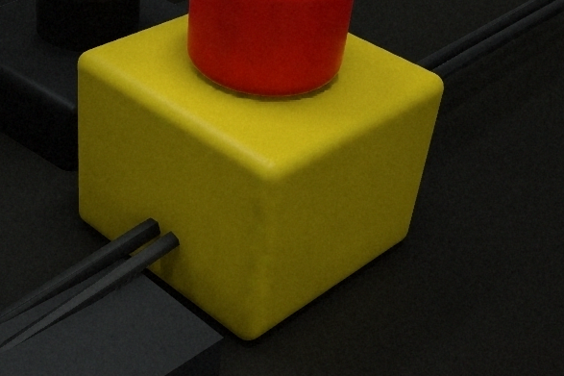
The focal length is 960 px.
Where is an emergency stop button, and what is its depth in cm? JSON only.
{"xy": [201, 149], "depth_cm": 22.4}
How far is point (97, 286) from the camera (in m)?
0.23
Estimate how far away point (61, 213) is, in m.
0.28
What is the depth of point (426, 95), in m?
0.25
